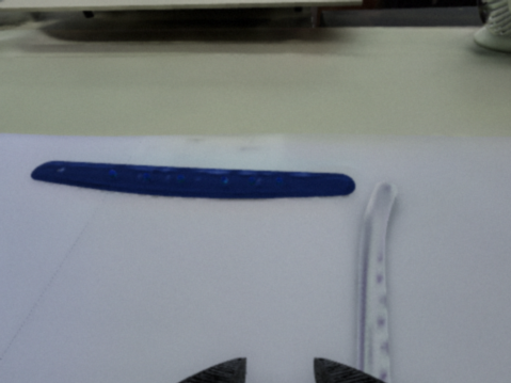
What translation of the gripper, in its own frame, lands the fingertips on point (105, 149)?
231 millimeters to the left, then 185 millimeters up, then 183 millimeters forward
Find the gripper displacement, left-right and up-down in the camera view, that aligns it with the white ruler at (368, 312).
71 millimeters to the right, then 16 millimeters up
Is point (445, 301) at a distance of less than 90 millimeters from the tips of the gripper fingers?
nope
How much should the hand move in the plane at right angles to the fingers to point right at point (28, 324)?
200 millimeters to the left, then 5 millimeters up
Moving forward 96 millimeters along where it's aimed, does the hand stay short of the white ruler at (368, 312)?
nope
